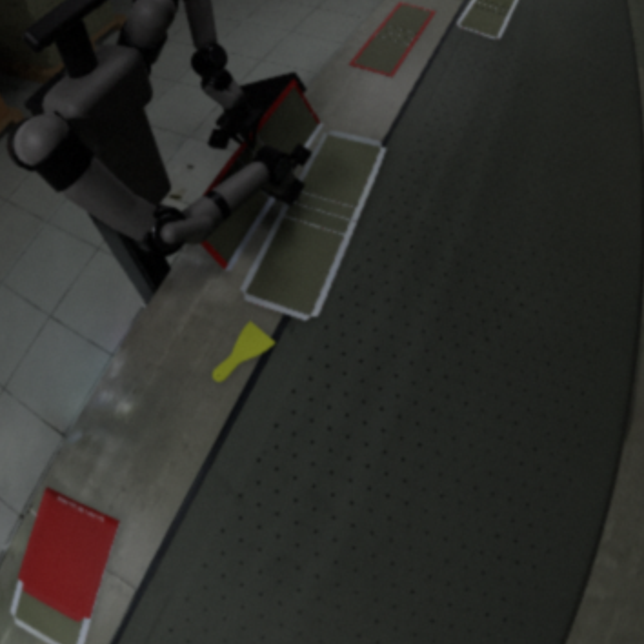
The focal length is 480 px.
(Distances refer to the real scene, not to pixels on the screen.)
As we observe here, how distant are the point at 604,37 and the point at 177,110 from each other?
2313mm

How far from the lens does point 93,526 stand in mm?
853

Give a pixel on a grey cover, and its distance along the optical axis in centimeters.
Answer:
(330,222), 115.9 centimeters

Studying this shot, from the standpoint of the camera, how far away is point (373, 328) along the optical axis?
1.049m

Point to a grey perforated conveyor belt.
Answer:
(333, 523)

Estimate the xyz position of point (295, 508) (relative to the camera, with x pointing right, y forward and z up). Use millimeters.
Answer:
(-53, 889, -365)

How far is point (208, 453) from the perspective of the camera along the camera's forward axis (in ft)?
3.063

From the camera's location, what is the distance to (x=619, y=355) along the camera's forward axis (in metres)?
1.007

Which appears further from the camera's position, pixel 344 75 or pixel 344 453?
pixel 344 75

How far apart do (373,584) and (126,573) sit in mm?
484

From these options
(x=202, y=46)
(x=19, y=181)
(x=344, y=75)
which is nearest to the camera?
(x=202, y=46)

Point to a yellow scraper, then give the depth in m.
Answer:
[261, 342], 1.029 m

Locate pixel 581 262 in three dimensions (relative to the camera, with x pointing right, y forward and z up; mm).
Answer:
(677, 1118, 142)

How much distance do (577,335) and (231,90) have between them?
0.990m

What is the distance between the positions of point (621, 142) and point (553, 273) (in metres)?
0.677

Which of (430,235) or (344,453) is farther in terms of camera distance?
(430,235)

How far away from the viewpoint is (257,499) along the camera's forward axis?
0.895 meters

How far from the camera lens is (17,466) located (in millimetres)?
1654

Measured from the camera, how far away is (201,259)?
3.682ft

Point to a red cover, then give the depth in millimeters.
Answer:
(66, 599), 781 millimeters

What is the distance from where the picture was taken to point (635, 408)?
949mm
